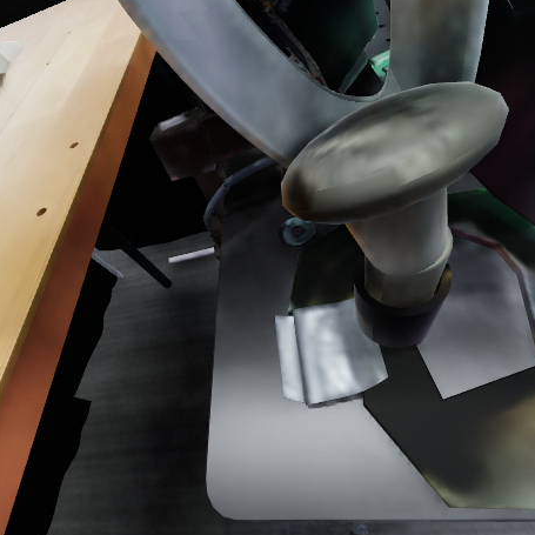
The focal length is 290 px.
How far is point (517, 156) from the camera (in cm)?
10.5
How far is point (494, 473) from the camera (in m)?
0.10
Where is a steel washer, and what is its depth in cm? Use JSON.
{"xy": [283, 232], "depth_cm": 17.1}
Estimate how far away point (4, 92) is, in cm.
38.2
